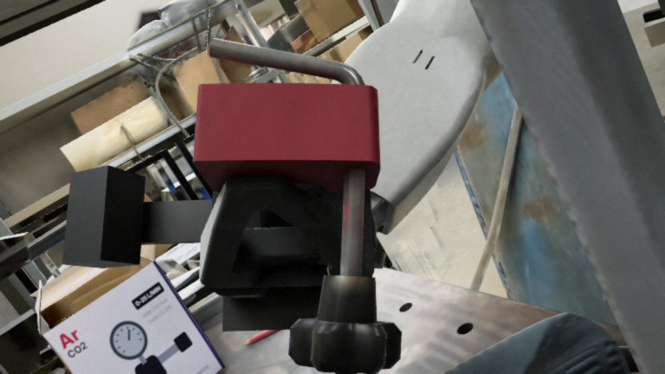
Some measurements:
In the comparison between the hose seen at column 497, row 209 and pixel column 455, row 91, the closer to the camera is pixel column 455, row 91.
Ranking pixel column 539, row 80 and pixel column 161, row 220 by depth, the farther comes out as pixel column 161, row 220.
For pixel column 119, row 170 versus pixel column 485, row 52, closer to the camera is pixel column 119, row 170.
